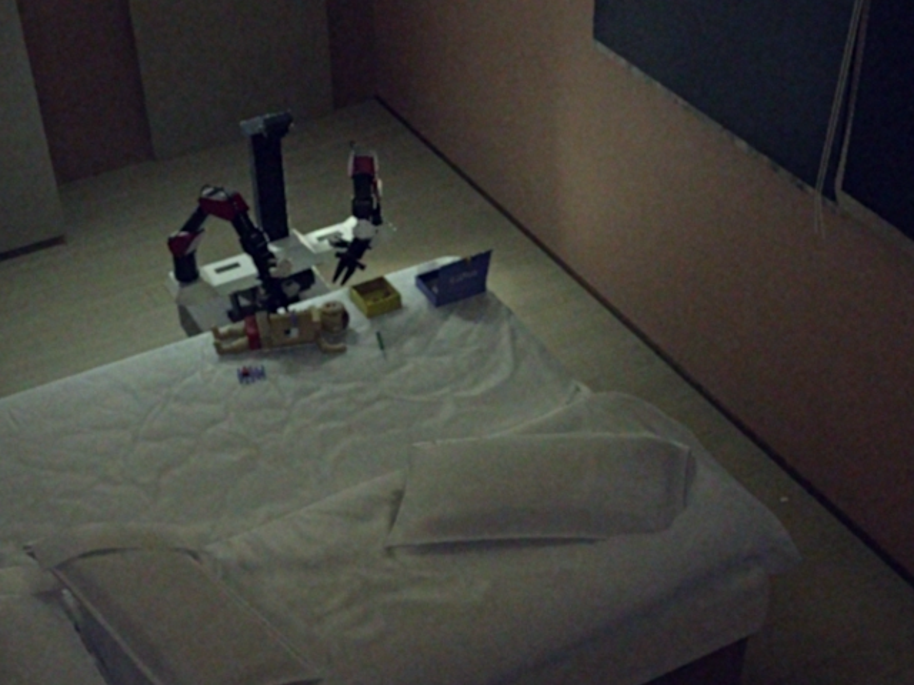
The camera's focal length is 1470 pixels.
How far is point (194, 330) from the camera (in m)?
5.386
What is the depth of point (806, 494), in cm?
498.5
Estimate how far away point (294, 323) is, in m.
4.501
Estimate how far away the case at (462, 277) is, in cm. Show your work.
Actual span: about 23.4 cm
Edge pixels: (421, 292), (488, 269)
Span in the image = sqrt((488 - 421)^2 + (292 - 269)^2) = 71 px
Depth = focal length * actual span / span in the image = 1470 * 23.4 / 71 = 484.5 cm
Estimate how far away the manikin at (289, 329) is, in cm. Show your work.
Actual span: about 43.0 cm
Edge pixels: (211, 331), (347, 329)
Span in the image = sqrt((347 - 211)^2 + (331 - 329)^2) = 136 px
Depth = focal length * actual span / span in the image = 1470 * 43.0 / 136 = 464.8 cm
